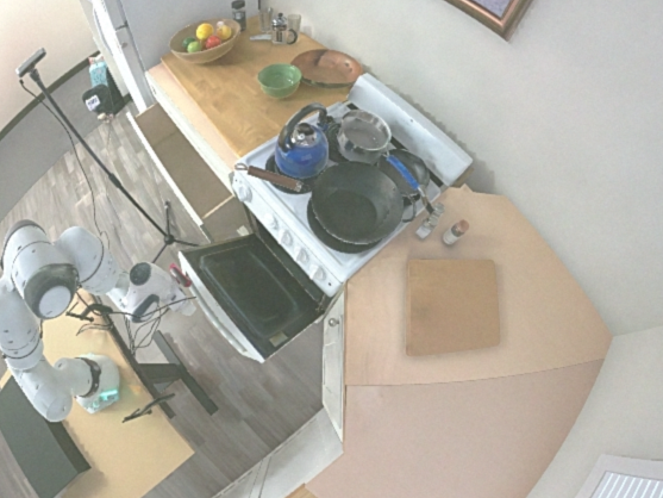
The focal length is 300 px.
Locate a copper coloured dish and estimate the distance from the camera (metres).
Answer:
[318, 64], 1.095 metres

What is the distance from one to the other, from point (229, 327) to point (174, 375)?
63.5cm

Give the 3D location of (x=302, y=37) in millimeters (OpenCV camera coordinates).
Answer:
(-146, -1003, 1182)

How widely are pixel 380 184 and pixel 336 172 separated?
0.421 feet

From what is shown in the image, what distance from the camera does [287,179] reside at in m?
0.739

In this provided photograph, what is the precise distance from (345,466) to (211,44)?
1.556 m

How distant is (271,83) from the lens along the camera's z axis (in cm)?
103.0

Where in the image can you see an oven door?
(283, 304)

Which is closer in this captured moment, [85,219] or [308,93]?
[308,93]

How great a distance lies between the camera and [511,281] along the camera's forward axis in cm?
85.9

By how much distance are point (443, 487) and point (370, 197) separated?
2.886 feet

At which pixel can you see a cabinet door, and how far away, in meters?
(325, 355), 1.419 meters

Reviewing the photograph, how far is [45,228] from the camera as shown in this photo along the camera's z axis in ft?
5.233

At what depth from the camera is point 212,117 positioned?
3.133 ft

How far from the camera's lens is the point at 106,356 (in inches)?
29.92

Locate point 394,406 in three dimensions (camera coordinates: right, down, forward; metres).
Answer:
(0.162, 0.413, 0.699)

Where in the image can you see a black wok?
(343, 199)

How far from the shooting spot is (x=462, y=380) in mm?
737

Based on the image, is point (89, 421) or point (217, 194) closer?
point (89, 421)

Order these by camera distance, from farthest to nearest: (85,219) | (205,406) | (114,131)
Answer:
(114,131) > (85,219) > (205,406)

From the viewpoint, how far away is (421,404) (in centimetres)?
70.6

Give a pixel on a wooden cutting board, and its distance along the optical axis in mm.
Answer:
[443, 297], 786 mm
